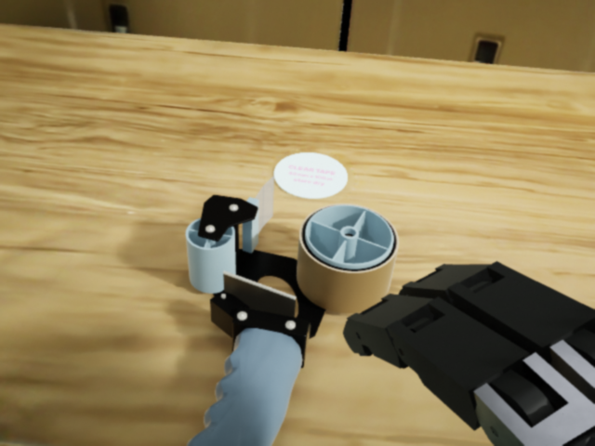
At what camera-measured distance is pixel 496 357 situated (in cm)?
21.3

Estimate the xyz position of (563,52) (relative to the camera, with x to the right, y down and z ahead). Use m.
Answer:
(0.550, -0.353, 1.324)

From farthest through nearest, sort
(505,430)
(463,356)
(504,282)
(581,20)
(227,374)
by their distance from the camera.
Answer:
(581,20), (227,374), (504,282), (463,356), (505,430)

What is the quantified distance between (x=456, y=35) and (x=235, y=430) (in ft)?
3.691

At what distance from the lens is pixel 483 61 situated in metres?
1.359

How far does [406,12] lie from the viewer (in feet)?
4.297

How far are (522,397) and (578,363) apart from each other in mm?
21

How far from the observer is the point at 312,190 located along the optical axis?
0.640 metres

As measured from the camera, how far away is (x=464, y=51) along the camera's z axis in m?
1.349

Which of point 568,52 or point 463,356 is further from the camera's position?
point 568,52

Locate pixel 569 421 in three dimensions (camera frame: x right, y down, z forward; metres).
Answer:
(0.079, 0.057, 0.185)

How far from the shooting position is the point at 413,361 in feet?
0.793

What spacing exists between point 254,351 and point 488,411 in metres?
0.268

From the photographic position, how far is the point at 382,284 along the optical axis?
51.2 centimetres

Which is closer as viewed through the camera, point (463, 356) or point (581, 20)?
point (463, 356)

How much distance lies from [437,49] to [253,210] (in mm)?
961

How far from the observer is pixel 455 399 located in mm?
218
